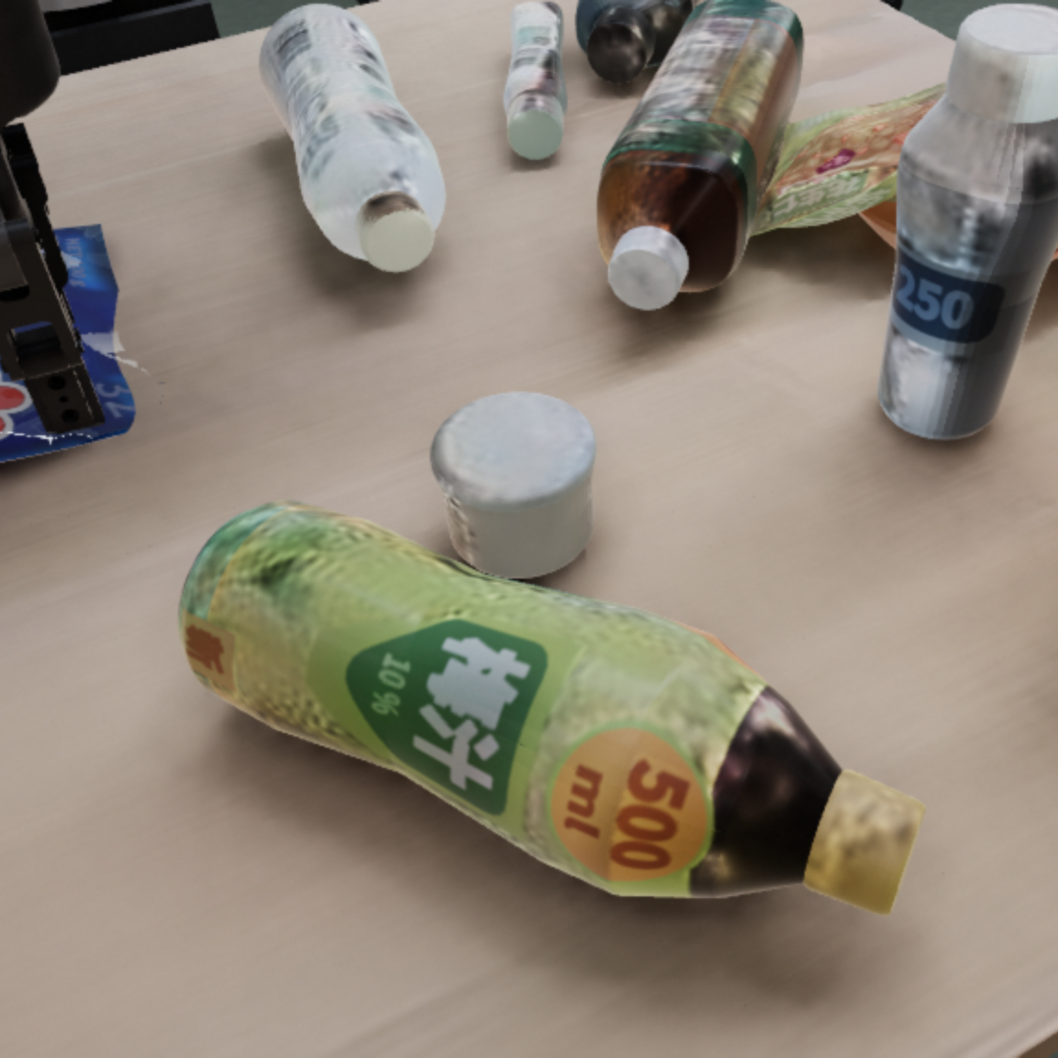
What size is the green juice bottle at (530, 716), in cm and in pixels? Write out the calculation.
Physical size ≈ 17.8 cm
Opposite edges: (182, 592), (820, 820)
Size in the image = √((820 - 182)² + (820 - 592)²) = 678 px
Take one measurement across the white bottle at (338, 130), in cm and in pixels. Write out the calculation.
Physical size ≈ 5.1 cm
Opposite edges: (296, 149), (400, 104)
Size in the image = √((400 - 296)² + (149 - 104)²) = 113 px
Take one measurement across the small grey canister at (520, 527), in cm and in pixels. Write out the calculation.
Physical size ≈ 4.9 cm
Opposite edges: (450, 535), (594, 519)
Size in the image = √((594 - 450)² + (535 - 519)²) = 145 px
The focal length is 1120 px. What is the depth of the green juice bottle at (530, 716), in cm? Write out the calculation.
Distance = focal length · physical size / size in the image = 1120 · 17.8 / 678 = 29.4 cm
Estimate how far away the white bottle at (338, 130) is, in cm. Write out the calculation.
Distance = focal length · physical size / size in the image = 1120 · 5.1 / 113 = 50.5 cm
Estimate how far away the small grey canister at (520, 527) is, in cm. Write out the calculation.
Distance = focal length · physical size / size in the image = 1120 · 4.9 / 145 = 37.8 cm
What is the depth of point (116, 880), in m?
0.309
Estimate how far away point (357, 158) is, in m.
0.471
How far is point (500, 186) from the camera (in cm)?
56.1
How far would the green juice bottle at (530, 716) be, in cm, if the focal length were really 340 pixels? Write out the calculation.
Distance = focal length · physical size / size in the image = 340 · 17.8 / 678 = 8.9 cm
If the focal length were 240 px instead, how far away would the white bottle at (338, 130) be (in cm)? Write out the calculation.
Distance = focal length · physical size / size in the image = 240 · 5.1 / 113 = 10.8 cm
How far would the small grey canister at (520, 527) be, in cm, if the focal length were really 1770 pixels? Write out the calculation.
Distance = focal length · physical size / size in the image = 1770 · 4.9 / 145 = 59.8 cm
